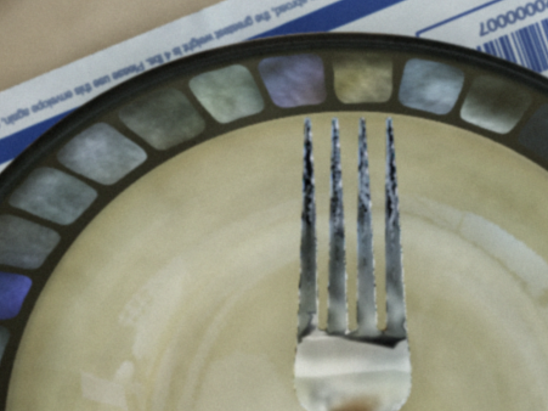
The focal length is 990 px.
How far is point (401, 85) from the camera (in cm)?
21.1
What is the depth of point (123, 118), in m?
0.20
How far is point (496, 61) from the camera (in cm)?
19.8
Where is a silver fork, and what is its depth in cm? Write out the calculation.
Location: (367, 375)
Opposite edges: (294, 367), (410, 367)
Apparent size = 410 - 294 = 116 px
Actual size: about 2.3 cm
Distance = focal length * actual size / apparent size = 990 * 2.3 / 116 = 19.6 cm
